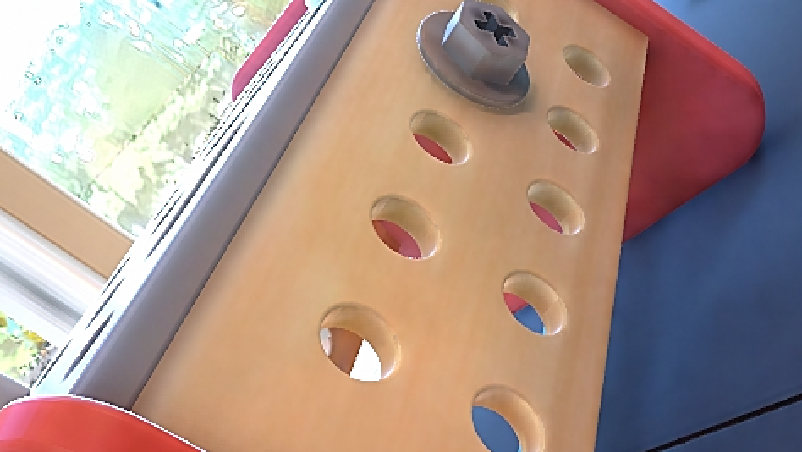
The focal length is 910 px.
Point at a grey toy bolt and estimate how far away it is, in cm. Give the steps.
Pixel: (452, 46)
Opposite edges: (439, 11), (524, 97)
Span in the image = sqrt((524 - 439)**2 + (97 - 11)**2) = 121 px
Real span ~ 3.3 cm
Distance from the camera = focal length * real span / span in the image = 910 * 3.3 / 121 = 24.8 cm
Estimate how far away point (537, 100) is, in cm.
25.0
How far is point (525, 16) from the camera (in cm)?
27.4
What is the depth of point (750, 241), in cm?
29.8
